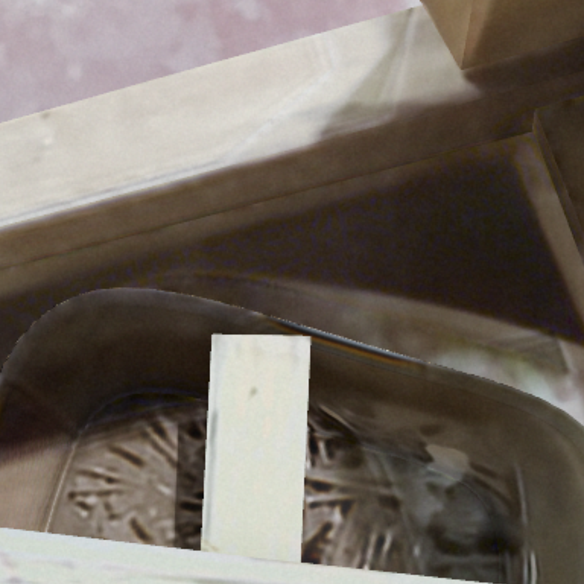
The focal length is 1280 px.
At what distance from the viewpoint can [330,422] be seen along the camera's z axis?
0.495 m

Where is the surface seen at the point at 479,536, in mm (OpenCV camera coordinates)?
(71, 93, 493)

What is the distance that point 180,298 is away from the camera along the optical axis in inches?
17.62

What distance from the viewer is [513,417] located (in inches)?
17.70

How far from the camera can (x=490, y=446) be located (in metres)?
0.473

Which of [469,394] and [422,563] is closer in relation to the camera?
[469,394]

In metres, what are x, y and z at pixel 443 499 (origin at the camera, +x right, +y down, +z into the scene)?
(0.058, 0.079, 0.495)

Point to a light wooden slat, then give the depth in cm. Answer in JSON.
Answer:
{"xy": [251, 371], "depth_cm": 43.0}

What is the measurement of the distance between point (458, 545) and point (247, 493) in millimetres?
109

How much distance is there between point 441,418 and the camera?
467 millimetres

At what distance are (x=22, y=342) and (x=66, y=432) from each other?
0.197 ft

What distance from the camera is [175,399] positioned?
50.1 cm

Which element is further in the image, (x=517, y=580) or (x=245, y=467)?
(x=517, y=580)

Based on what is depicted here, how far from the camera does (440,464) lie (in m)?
0.502

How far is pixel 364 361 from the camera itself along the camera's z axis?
44.6cm

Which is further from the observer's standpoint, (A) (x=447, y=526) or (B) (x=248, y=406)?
(A) (x=447, y=526)

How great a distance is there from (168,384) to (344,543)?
0.091m

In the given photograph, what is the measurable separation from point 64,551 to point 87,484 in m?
0.115
